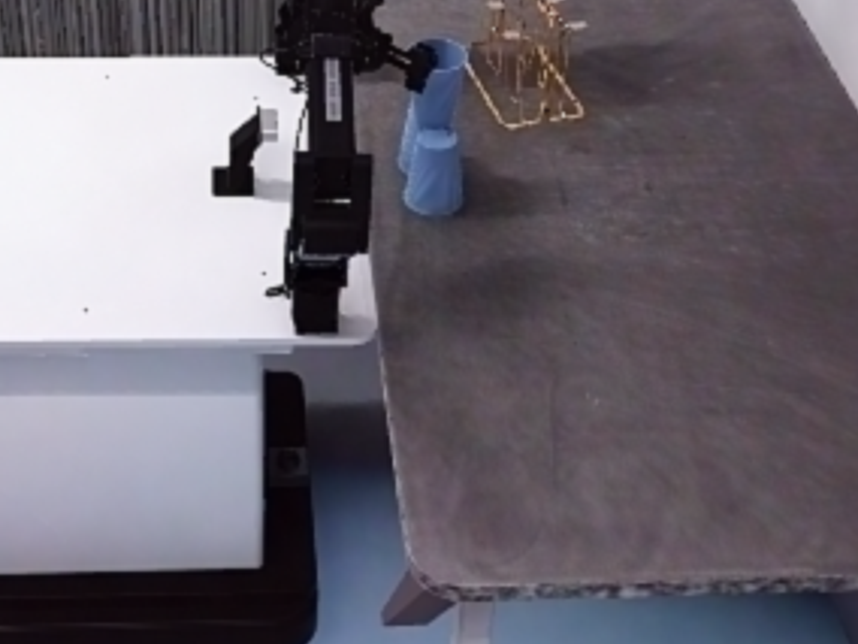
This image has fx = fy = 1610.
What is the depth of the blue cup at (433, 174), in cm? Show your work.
Physical size ≈ 12.3 cm
Edges: (433, 130), (433, 216)
Apparent size = 216 - 130 = 86 px
Depth = focal length * physical size / apparent size = 1610 * 12.3 / 86 = 230.3 cm
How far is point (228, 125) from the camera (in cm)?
243.8
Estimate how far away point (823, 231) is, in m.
2.220
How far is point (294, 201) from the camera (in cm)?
173.1
